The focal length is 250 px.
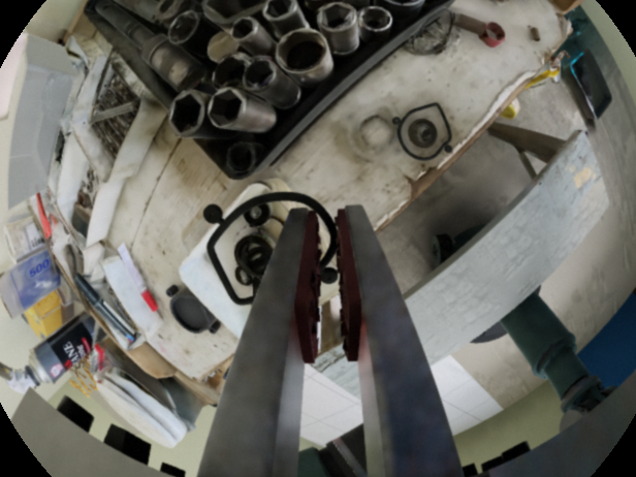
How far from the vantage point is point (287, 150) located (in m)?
0.18

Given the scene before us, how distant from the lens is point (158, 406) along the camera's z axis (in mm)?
238

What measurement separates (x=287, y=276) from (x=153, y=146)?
0.762ft

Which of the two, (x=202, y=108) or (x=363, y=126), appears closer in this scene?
(x=202, y=108)

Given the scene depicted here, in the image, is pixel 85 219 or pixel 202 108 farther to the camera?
pixel 85 219

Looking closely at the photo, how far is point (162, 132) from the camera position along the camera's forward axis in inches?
7.29

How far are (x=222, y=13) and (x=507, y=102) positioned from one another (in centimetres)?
22.3

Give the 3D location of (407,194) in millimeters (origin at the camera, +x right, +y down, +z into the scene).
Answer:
(65, -32, 173)

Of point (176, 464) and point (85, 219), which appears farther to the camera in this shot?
point (176, 464)

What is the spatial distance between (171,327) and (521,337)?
2.729 ft

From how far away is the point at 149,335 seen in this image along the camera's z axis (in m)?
0.23

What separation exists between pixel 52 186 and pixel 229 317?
318 millimetres

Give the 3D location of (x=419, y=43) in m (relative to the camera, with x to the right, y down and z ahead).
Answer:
(0.074, -0.142, 0.132)

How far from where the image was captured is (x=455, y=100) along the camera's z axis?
0.14 meters

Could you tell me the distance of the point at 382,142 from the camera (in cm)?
16.3

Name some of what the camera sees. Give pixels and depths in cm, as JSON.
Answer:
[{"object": "white bin", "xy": [99, 221], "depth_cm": 20.7}, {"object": "grey plastic box", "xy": [45, 175], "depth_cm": 17.4}, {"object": "dark socket", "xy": [193, 37], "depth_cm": 11.7}]

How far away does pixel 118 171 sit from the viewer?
0.569 feet

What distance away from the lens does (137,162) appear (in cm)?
19.3
